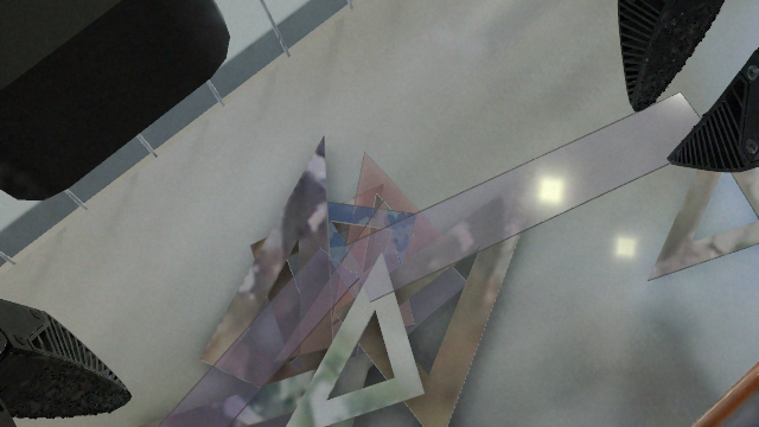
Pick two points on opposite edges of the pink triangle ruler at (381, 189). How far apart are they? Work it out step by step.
Actual size: about 2.0 cm
Endpoints: (364, 206), (392, 180)
Size in the image = sqrt((392 - 364)^2 + (206 - 180)^2) = 38 px
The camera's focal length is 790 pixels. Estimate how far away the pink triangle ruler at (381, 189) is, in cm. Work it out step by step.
Depth = focal length * actual size / size in the image = 790 * 2.0 / 38 = 41.6 cm
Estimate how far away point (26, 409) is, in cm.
27.6
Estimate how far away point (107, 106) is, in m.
0.122
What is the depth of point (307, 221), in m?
0.407
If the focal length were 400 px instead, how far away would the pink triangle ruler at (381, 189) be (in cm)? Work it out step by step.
Depth = focal length * actual size / size in the image = 400 * 2.0 / 38 = 21.1 cm
